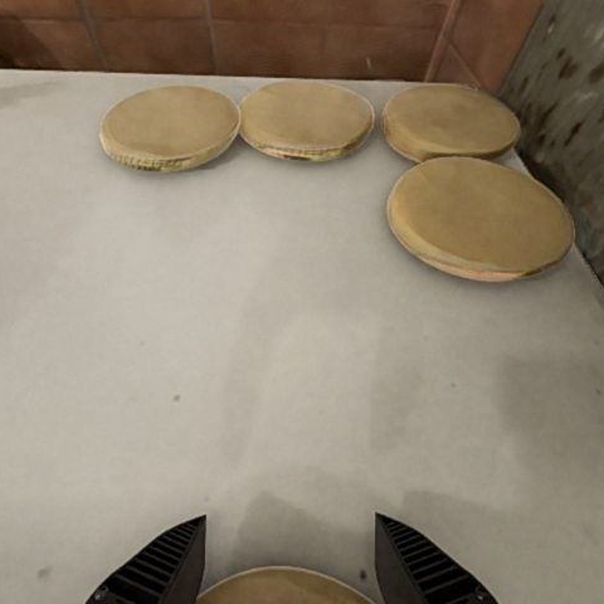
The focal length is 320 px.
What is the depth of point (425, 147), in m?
0.321
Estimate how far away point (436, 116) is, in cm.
35.3
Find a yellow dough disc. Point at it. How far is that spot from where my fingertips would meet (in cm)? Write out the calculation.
Where the fingertips would meet: at (290, 525), depth ≈ 15.3 cm
Yellow dough disc: at (276, 118), depth ≈ 34.8 cm
Forward = object depth - fingertip depth = 34.8 - 15.3 = 19.5 cm
Right of the fingertips ≈ -1.4 cm
Down from the fingertips ≈ -30.6 cm
Straight-line distance = √(forward² + right² + down²) = √(19.5² + (-1.4)² + (-30.6)²) = 36.3 cm
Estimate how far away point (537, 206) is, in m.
0.274
